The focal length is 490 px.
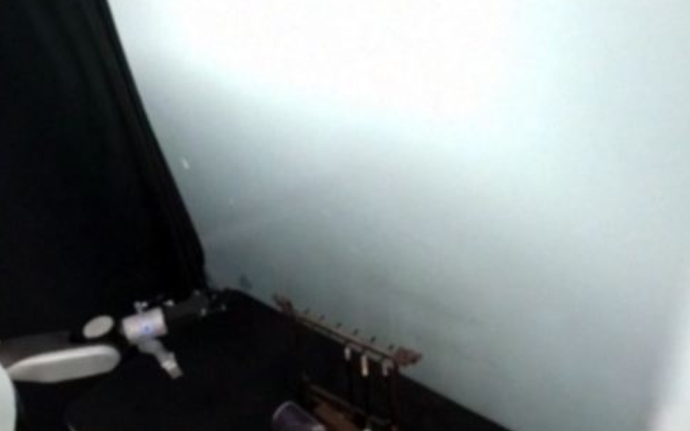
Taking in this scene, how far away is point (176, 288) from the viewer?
1671 mm

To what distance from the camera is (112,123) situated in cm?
137.3

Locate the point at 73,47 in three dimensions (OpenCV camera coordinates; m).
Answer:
(-0.706, -0.418, 1.258)

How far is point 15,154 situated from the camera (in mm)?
1205

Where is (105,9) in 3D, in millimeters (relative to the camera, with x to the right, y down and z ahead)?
(-630, -519, 1284)

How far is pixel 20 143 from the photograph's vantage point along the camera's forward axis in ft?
3.973

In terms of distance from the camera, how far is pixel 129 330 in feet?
3.022

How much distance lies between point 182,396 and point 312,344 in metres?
0.391

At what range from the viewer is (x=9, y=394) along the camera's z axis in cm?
41.4

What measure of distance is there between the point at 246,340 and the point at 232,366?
0.104 meters

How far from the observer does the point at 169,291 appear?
165.2cm

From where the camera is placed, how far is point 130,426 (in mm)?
1186

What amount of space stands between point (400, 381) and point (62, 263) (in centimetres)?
101.3
